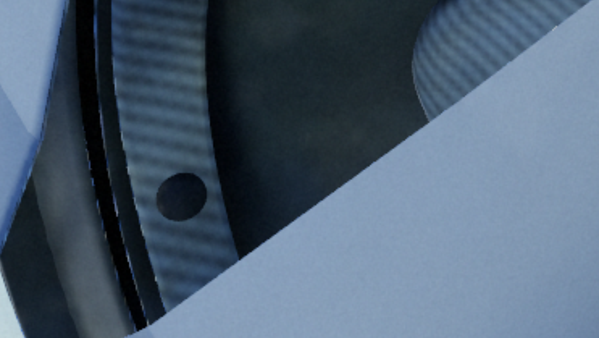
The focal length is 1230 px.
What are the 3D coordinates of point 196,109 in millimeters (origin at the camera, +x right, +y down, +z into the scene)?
(-19, -11, 231)

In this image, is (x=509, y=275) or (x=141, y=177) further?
(x=141, y=177)

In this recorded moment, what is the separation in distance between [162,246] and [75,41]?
0.043m

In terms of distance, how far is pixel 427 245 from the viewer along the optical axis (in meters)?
0.062

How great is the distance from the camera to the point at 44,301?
0.258 metres

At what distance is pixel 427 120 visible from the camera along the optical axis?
0.245 metres

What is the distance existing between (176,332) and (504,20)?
154 millimetres

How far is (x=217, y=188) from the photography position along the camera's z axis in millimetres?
242

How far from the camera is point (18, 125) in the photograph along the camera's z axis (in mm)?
98

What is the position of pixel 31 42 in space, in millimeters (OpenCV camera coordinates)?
(-22, -10, 100)

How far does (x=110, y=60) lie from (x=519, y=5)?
0.075 metres

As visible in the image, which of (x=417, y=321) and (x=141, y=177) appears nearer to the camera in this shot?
(x=417, y=321)

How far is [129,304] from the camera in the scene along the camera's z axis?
263 millimetres

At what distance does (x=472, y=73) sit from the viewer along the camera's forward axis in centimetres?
23.0

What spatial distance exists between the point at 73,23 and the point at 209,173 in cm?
3.8

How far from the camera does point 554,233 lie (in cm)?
5.7

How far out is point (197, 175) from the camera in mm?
239

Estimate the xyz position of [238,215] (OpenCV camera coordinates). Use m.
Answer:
(-0.013, 0.010, 0.255)

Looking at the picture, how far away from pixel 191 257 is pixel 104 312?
27 millimetres
